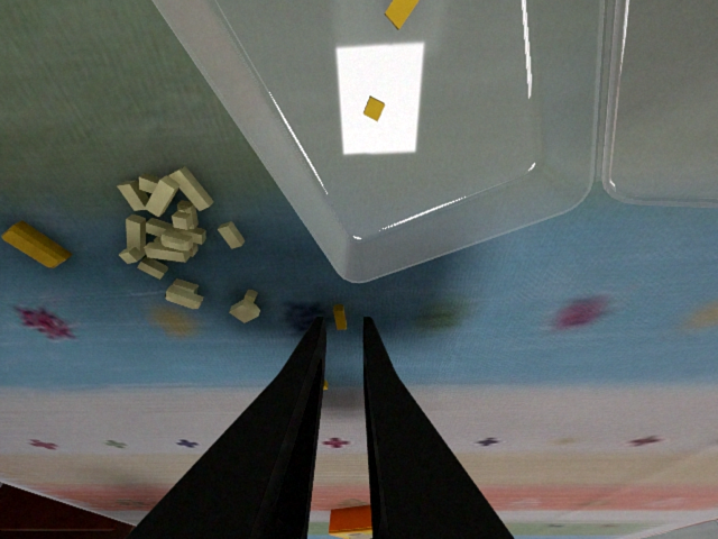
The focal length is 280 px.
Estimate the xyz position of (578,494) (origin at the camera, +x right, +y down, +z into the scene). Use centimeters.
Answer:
(24.4, 25.0, 30.7)

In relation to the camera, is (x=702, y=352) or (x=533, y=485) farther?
(x=533, y=485)

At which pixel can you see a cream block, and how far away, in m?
[168, 186], 0.077 m

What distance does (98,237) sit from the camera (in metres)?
0.097

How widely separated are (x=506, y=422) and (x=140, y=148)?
24.3cm

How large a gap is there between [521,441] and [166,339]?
251 mm

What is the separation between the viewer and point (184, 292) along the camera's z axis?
0.350ft

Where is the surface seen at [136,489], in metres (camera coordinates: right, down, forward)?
(-0.247, 0.243, 0.306)

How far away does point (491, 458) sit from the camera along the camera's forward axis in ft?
0.775

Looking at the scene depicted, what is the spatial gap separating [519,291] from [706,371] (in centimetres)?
13.4

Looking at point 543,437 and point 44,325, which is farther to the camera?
point 543,437

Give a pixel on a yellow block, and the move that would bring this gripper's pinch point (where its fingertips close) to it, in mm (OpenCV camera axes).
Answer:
(15, 237), offset (-108, -33, -19)

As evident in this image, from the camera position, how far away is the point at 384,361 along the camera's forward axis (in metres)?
0.079

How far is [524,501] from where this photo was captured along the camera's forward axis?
328 mm

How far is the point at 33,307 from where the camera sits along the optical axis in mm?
120

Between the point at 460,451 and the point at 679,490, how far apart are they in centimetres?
27.8

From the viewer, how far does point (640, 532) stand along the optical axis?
45.3 cm

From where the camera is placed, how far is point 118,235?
0.316 feet
